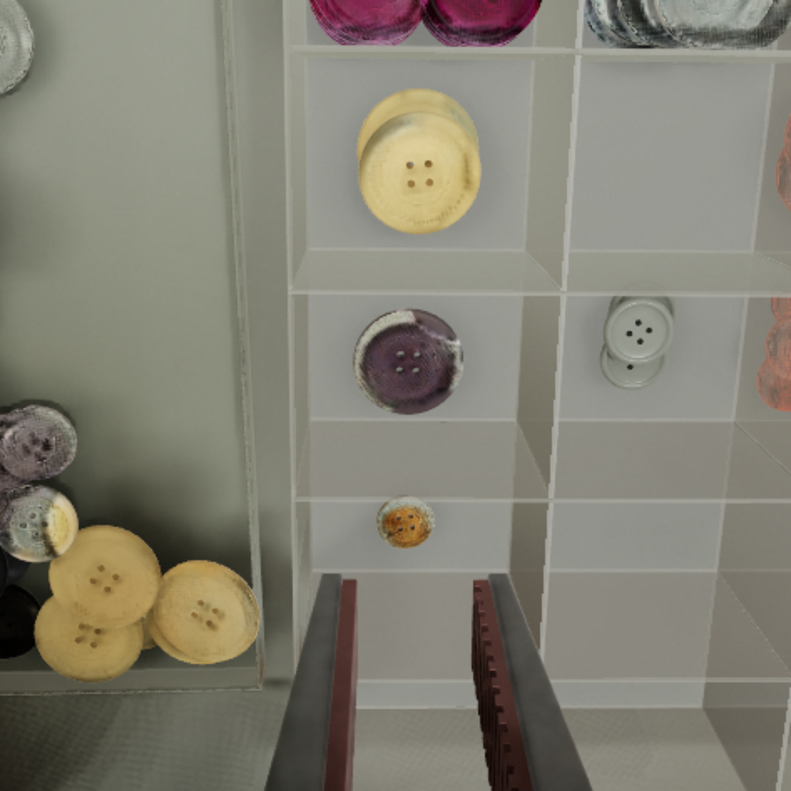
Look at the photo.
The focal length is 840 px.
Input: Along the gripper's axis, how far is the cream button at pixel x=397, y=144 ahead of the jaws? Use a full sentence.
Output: In the pointing direction, the distance still to close between the jaws and the cream button at pixel x=397, y=144 is 5.5 cm.
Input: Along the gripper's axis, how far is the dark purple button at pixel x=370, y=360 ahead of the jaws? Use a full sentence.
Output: In the pointing direction, the distance still to close between the jaws and the dark purple button at pixel x=370, y=360 is 5.9 cm.
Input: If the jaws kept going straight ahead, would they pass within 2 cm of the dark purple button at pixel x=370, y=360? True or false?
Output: false
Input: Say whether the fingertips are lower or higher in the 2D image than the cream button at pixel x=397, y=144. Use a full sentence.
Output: The fingertips are lower in the 2D image.
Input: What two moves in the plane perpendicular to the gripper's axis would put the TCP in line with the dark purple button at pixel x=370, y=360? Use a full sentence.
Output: The in-plane displacement from the gripper axis to the dark purple button at pixel x=370, y=360 amounts to 1.0 cm left and 3.6 cm up.
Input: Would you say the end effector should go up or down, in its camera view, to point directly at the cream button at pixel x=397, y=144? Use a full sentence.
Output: Aiming the end effector at the cream button at pixel x=397, y=144 requires, in the camera image, a move up.
